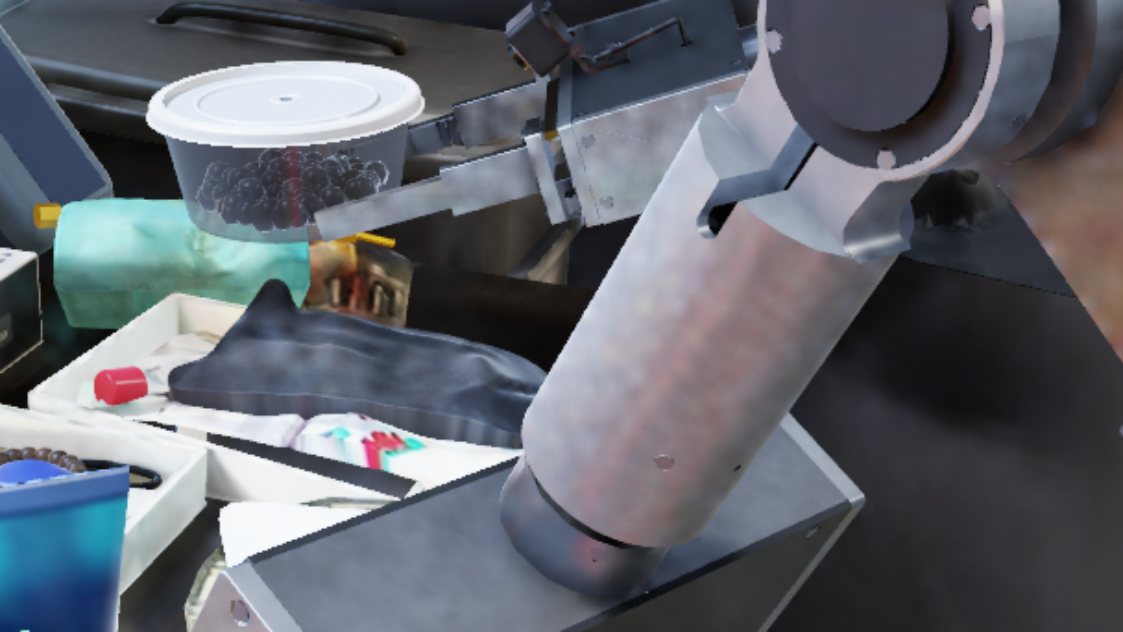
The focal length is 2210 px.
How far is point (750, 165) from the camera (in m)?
0.39
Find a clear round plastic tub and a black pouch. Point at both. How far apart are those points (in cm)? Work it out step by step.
Clear round plastic tub: at (276, 159), depth ~ 89.2 cm
Black pouch: at (265, 340), depth ~ 92.1 cm
Difference in the image plane ~ 7.1 cm
Depth difference = 92.1 - 89.2 = 2.9 cm
Total distance = sqrt(difference in the image plane**2 + depth difference**2) = sqrt(7.1**2 + 2.9**2) = 7.7 cm
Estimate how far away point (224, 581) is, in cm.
41.5
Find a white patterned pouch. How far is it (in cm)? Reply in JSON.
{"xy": [394, 455], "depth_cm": 85.4}
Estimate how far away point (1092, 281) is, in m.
0.39
